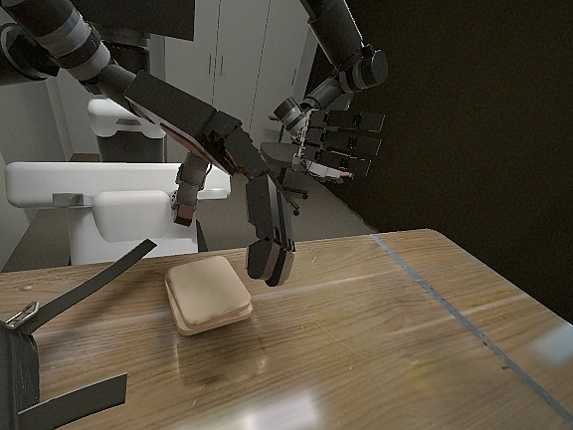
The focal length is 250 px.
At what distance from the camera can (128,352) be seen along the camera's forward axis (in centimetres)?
26.5

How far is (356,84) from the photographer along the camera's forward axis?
891 millimetres

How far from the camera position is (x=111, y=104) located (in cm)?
51.6

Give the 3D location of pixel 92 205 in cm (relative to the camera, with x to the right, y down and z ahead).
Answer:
(-47.6, -2.3, 53.6)

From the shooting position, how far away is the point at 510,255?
163.5 cm

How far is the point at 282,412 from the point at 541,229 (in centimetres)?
180.8

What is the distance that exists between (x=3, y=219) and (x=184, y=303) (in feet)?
5.368

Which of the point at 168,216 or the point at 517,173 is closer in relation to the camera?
the point at 168,216

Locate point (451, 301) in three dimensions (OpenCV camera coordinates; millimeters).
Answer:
(283, 155, 503)

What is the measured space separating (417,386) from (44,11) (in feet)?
2.137

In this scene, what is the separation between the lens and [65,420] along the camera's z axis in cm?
16.2

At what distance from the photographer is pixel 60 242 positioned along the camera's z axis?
134.3cm

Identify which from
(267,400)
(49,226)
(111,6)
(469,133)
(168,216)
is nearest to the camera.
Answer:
(267,400)

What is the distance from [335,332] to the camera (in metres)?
0.374

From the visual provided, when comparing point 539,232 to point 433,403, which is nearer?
point 433,403

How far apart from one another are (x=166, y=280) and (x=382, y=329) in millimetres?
328

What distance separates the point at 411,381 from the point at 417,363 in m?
0.032

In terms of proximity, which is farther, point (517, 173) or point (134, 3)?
point (517, 173)

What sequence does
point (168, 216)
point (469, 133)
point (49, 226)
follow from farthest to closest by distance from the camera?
point (469, 133)
point (49, 226)
point (168, 216)

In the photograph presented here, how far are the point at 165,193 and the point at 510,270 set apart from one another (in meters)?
1.915

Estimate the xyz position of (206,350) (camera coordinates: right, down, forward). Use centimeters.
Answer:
(-10.3, 16.7, 29.6)

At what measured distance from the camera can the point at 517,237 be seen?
1.596 meters

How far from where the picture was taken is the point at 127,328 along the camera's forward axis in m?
0.286
